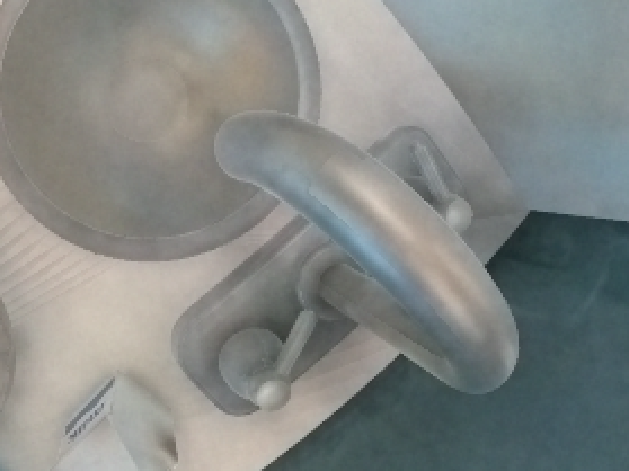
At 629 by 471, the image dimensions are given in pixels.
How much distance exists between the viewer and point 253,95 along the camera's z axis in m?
0.280

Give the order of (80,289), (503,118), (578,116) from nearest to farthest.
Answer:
(578,116)
(80,289)
(503,118)

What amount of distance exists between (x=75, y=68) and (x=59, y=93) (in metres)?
0.017

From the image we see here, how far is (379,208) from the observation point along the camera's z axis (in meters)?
0.100

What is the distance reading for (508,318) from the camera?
11.0cm

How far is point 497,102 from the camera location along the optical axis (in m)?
0.253

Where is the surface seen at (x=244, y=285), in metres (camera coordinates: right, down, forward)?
(-0.030, 0.022, 0.242)

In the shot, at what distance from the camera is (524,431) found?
21.6 cm

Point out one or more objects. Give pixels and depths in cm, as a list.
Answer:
- tap handle [264, 357]: 21.9 cm
- spout [409, 249]: 9.9 cm
- milk carton [122, 451]: 18.0 cm
- sink bowl [136, 95]: 28.3 cm

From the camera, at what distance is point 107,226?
238 millimetres

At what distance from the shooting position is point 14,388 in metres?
0.230

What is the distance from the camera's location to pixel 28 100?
236 mm

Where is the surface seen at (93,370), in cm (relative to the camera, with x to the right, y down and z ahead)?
(-10.0, 6.7, 24.0)

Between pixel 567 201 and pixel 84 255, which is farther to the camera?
pixel 567 201

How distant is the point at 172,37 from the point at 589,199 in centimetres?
23.5

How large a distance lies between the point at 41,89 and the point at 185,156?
0.086 meters

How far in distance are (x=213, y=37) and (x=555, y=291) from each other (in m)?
0.230

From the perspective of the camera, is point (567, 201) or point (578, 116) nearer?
point (578, 116)
